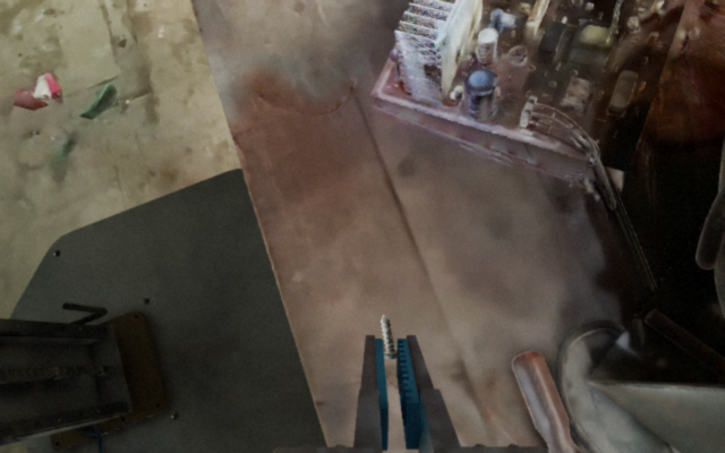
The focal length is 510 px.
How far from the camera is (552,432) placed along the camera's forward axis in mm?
327

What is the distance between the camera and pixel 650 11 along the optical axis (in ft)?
1.238

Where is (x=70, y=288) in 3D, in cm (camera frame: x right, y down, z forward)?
(-50.6, 10.7, 88.7)

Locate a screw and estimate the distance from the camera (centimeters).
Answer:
[392, 356], 19.8 centimeters

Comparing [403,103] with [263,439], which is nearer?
[403,103]

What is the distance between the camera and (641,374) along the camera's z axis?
339 millimetres

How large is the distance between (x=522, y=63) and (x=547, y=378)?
22.5 centimetres

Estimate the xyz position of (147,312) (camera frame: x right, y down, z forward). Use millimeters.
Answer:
(-362, 144, 863)

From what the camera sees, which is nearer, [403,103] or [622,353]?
[622,353]

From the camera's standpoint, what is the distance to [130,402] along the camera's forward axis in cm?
78.6

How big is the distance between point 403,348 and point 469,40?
0.917ft

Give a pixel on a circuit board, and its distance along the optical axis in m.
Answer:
[561, 92], 0.369 m

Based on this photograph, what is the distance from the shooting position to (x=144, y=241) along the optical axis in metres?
0.893

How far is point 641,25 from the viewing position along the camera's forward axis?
37.5cm

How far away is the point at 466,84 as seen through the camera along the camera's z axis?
346 mm

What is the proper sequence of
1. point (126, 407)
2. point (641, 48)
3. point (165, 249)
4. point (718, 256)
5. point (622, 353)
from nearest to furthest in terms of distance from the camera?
point (718, 256), point (622, 353), point (641, 48), point (126, 407), point (165, 249)

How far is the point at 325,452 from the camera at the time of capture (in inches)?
4.60

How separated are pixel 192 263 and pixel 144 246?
0.094 meters

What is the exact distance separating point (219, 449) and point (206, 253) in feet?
1.034

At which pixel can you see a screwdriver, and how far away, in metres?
(554,417), 0.327 metres
